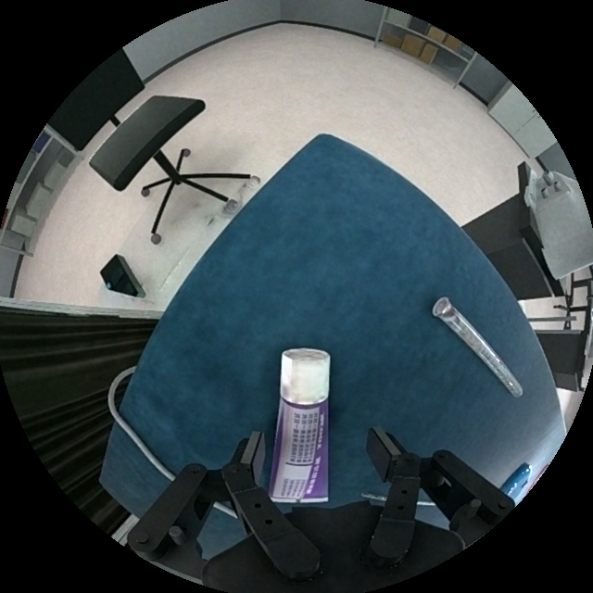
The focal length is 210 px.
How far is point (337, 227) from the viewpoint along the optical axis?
0.162 m

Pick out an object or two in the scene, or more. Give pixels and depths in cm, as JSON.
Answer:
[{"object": "office chair", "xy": [122, 162], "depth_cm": 43.9}, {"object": "clear tube", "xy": [464, 329], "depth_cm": 13.9}, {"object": "black case", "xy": [124, 283], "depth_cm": 81.9}, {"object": "white power strip cable", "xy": [110, 395], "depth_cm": 14.8}]

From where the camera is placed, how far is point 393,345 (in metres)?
0.154

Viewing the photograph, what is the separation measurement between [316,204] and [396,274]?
0.089 metres

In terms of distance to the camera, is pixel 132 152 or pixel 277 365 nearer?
pixel 277 365

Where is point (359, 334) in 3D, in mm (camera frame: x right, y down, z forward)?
(49, 30, 155)

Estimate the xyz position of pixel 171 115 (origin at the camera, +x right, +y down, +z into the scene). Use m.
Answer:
(-0.451, -0.656, 0.457)

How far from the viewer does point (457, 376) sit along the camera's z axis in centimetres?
15.1

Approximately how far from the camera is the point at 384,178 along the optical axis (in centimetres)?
16.8

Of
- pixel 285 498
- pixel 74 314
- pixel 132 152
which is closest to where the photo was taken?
pixel 285 498

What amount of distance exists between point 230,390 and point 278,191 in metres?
0.171

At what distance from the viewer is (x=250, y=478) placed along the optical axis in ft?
0.220

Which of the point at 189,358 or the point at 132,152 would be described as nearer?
the point at 189,358

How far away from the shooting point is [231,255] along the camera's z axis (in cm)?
15.9

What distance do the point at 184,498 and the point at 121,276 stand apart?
1.177 m

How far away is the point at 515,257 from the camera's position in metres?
0.199

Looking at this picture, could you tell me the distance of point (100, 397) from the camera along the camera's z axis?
291 millimetres

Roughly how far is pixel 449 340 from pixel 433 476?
12.8 centimetres
